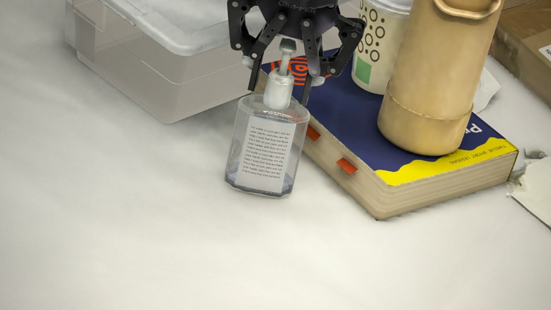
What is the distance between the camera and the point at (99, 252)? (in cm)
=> 219 cm
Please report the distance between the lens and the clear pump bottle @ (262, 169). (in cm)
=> 230 cm
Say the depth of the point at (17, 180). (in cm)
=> 226 cm
